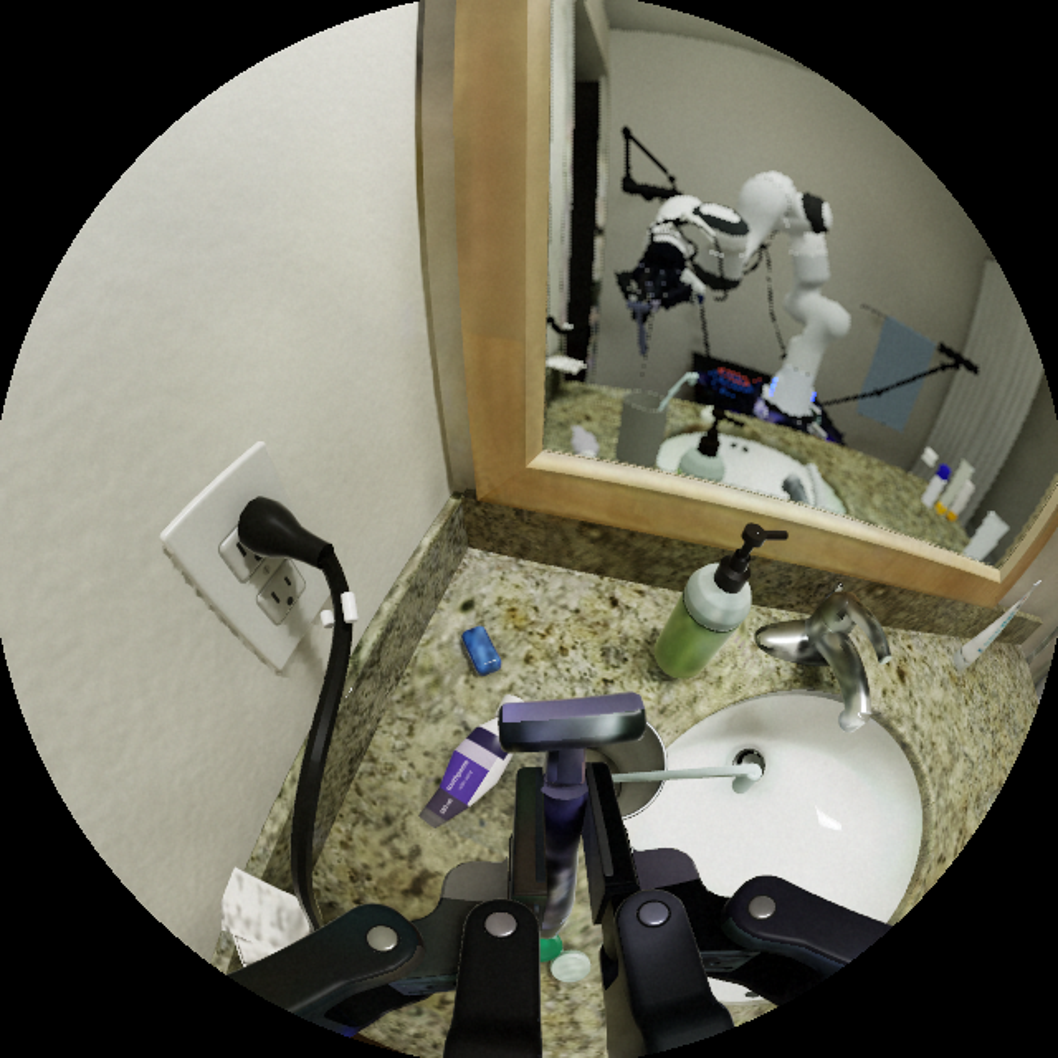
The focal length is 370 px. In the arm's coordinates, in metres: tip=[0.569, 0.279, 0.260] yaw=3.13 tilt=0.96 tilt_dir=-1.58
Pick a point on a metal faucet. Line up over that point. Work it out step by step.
Metal faucet: pixel (786, 640)
Where the gripper would land: (537, 815)
Gap right in the picture: about 0.278 m
Gap up in the picture: about 0.142 m
Picture right, in the arm's axes = (cos(yaw), sin(yaw)) = (cos(3.13), sin(3.13)) = (-1.000, 0.012)
Picture up, in the arm's axes = (-sin(yaw), cos(yaw)) = (-0.012, -1.000)
Move = gap right * picture right + gap up * picture up = 0.278 * (-1.000, 0.012) + 0.142 * (-0.012, -1.000) = (-0.280, -0.139) m
New position = tip + move = (0.569, 0.279) + (-0.280, -0.139) = (0.289, 0.140) m
Length of the move = sqrt((-0.280)^2 + (-0.139)^2) = 0.313 m
Lined up before moving (within 0.02 m)? 0.313 >= 0.02, so no
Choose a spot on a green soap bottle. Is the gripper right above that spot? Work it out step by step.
Green soap bottle: pixel (706, 605)
Where the gripper would land: (537, 815)
Gap right in the picture: about 0.128 m
Gap up in the picture: about 0.134 m
Picture right, in the arm's axes = (cos(yaw), sin(yaw)) = (cos(3.13), sin(3.13)) = (-1.000, 0.012)
Picture up, in the arm's axes = (-sin(yaw), cos(yaw)) = (-0.012, -1.000)
Move = gap right * picture right + gap up * picture up = 0.128 * (-1.000, 0.012) + 0.134 * (-0.012, -1.000) = (-0.130, -0.132) m
New position = tip + move = (0.569, 0.279) + (-0.130, -0.132) = (0.439, 0.147) m
Length of the move = sqrt((-0.130)^2 + (-0.132)^2) = 0.185 m
Lined up (within 0.02 m)? 0.185 >= 0.02, so no
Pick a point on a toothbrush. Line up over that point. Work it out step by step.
Toothbrush: pixel (754, 772)
Where the gripper would land: (537, 815)
Gap right in the picture: about 0.097 m
Gap up in the picture: about 0.000 m
Picture right, in the arm's axes = (cos(yaw), sin(yaw)) = (cos(3.13), sin(3.13)) = (-1.000, 0.012)
Picture up, in the arm's axes = (-sin(yaw), cos(yaw)) = (-0.012, -1.000)
Move = gap right * picture right + gap up * picture up = 0.097 * (-1.000, 0.012) + 0.000 * (-0.012, -1.000) = (-0.097, 0.001) m
New position = tip + move = (0.569, 0.279) + (-0.097, 0.001) = (0.472, 0.280) m
Length of the move = sqrt((-0.097)^2 + 0.001^2) = 0.097 m
Lined up before moving (within 0.02 m)? 0.097 >= 0.02, so no
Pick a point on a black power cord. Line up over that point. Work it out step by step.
Black power cord: pixel (262, 518)
Where the gripper would land: (537, 815)
Gap right in the picture: about -0.130 m
Gap up in the picture: about 0.091 m
Picture right, in the arm's axes = (cos(yaw), sin(yaw)) = (cos(3.13), sin(3.13)) = (-1.000, 0.012)
Picture up, in the arm's axes = (-sin(yaw), cos(yaw)) = (-0.012, -1.000)
Move = gap right * picture right + gap up * picture up = -0.130 * (-1.000, 0.012) + 0.091 * (-0.012, -1.000) = (0.129, -0.093) m
New position = tip + move = (0.569, 0.279) + (0.129, -0.093) = (0.698, 0.186) m
Length of the move = sqrt(0.129^2 + (-0.093)^2) = 0.159 m
Lined up before moving (within 0.02 m)? 0.159 >= 0.02, so no
